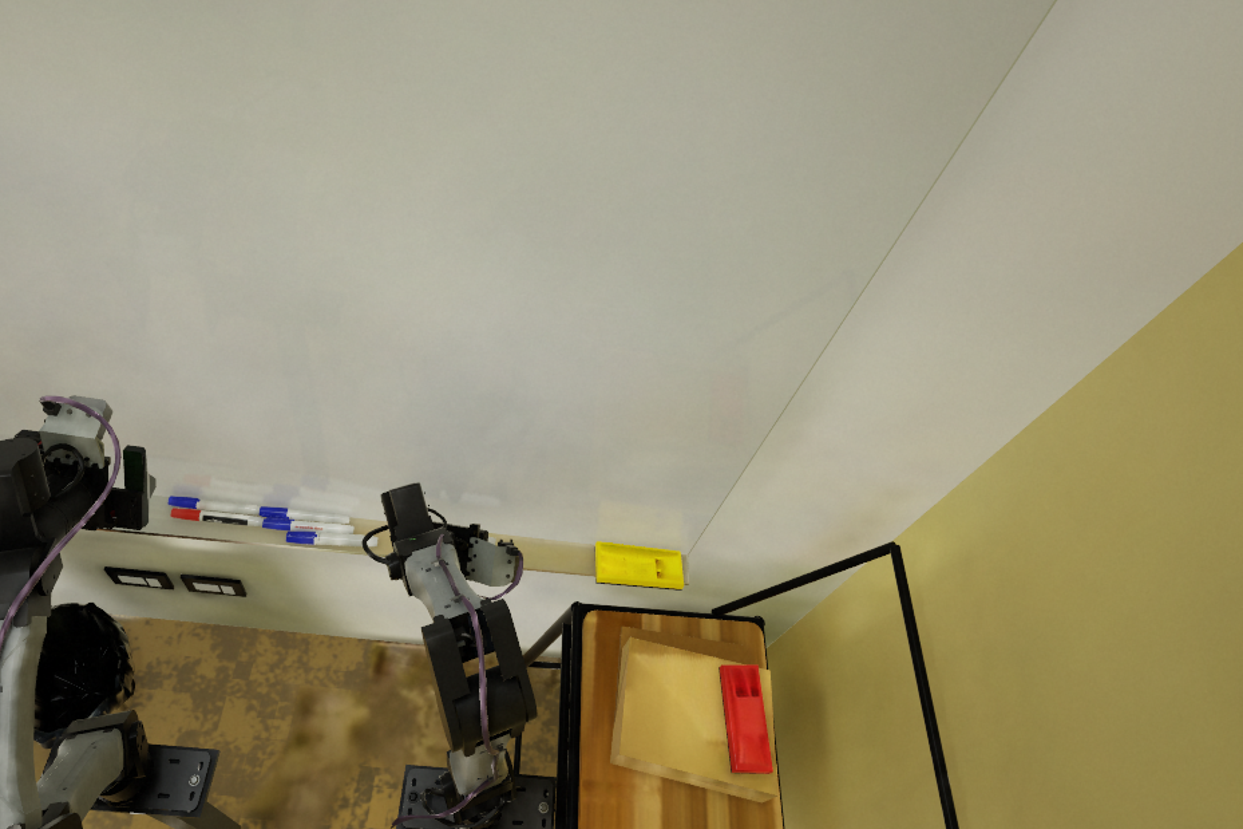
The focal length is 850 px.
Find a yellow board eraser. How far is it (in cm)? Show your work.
Position in the image: (621, 567)
Edges: (595, 562), (682, 569)
Size in the image = sqrt((682 - 595)^2 + (569 - 562)^2) = 87 px
True size ≈ 14.3 cm
Distance = focal length * true size / size in the image = 850 * 14.3 / 87 = 139.7 cm
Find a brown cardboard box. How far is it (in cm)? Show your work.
Position in the image: (676, 668)
Edges: (688, 783), (710, 640)
Size in the image = sqrt((710 - 688)^2 + (783 - 640)^2) = 145 px
True size ≈ 21.5 cm
Distance = focal length * true size / size in the image = 850 * 21.5 / 145 = 126.0 cm
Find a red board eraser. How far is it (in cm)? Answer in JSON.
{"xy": [755, 747], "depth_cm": 120.1}
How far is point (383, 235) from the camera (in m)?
0.830
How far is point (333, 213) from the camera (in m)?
0.809
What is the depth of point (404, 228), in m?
0.820
